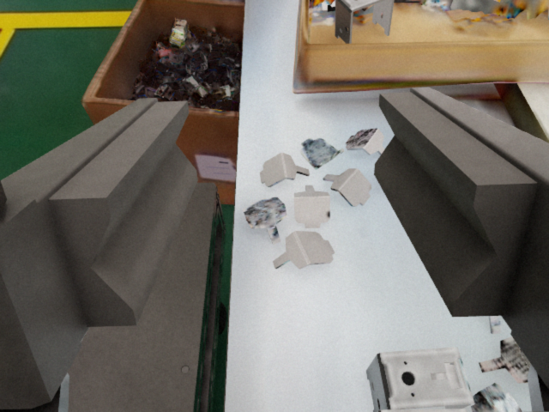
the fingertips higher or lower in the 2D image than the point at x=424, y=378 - Higher.
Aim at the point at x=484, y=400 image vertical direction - Down.
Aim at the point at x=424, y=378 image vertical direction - Down.
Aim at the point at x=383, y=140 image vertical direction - Down.
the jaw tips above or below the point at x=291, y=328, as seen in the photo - Above.
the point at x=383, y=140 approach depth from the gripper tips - 6.1in.
